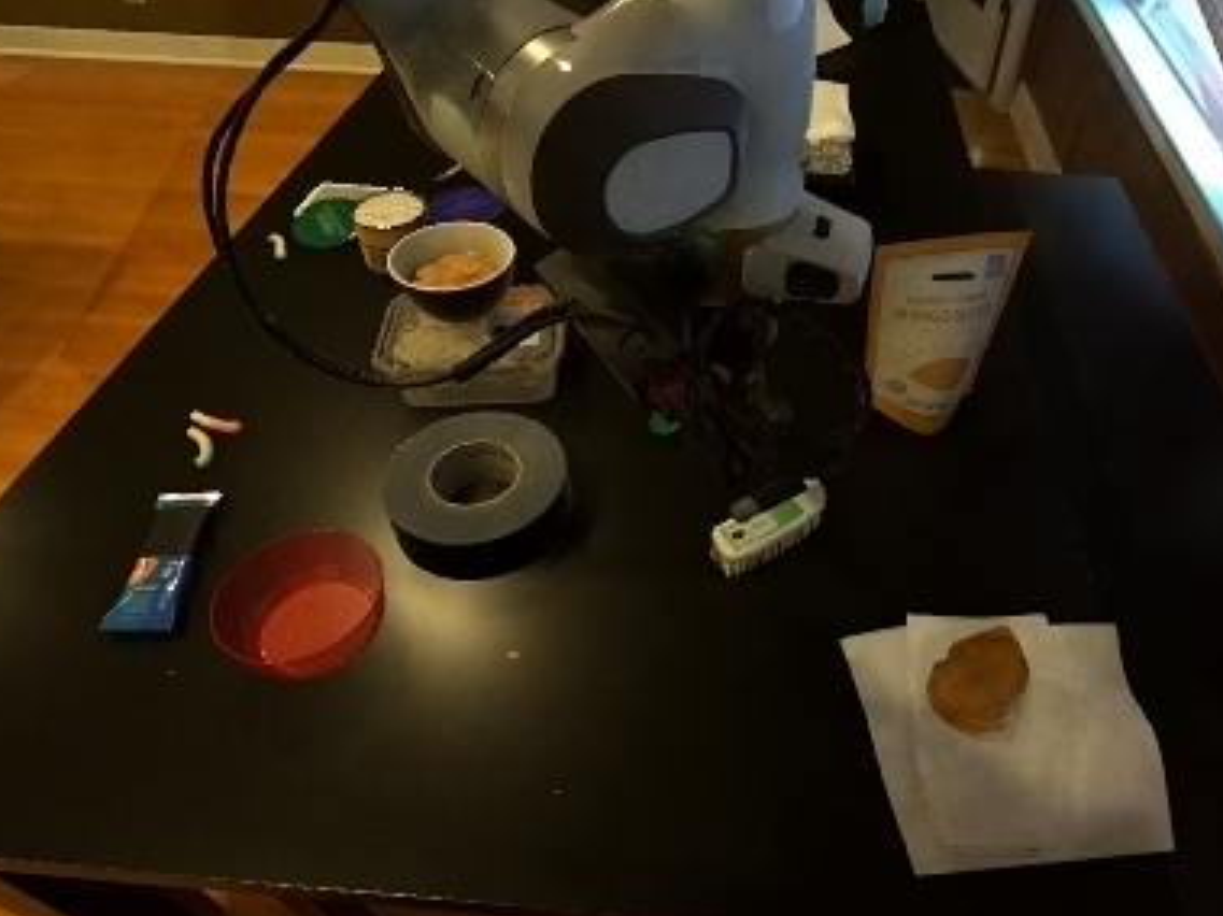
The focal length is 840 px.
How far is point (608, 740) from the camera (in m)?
0.606
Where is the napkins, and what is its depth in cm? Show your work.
Position in the image: (1095, 756)
Endpoints: (874, 750), (1148, 723)
Span in pixels = sqrt((1148 - 874)^2 + (750 - 723)^2) = 275 px
Real span: about 20.2 cm
Depth = focal length * real span / span in pixels = 840 * 20.2 / 275 = 61.7 cm
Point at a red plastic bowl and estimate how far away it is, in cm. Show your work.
Position in the image: (292, 598)
Endpoints: (213, 604), (383, 604)
Span in pixels = 383 - 213 = 170 px
Real span: about 12.8 cm
Depth = focal length * real span / span in pixels = 840 * 12.8 / 170 = 63.2 cm
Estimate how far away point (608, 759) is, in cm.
59.6
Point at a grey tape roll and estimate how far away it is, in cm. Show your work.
Position in the image: (437, 520)
Endpoints: (381, 496), (570, 496)
Span in pixels = 570 - 381 = 189 px
Real span: about 15.3 cm
Depth = focal length * real span / span in pixels = 840 * 15.3 / 189 = 68.0 cm
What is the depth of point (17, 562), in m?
0.699
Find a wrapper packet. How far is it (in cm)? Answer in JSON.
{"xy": [188, 530], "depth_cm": 70.9}
